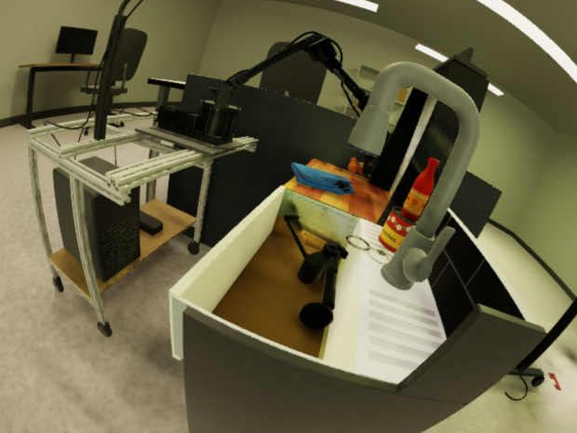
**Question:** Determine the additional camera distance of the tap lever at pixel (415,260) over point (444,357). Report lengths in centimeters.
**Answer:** 12.0

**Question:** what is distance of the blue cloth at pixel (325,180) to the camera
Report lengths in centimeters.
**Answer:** 58.0

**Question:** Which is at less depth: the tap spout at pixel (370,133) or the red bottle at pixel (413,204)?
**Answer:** tap spout

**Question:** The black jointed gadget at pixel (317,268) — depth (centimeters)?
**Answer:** 38.1

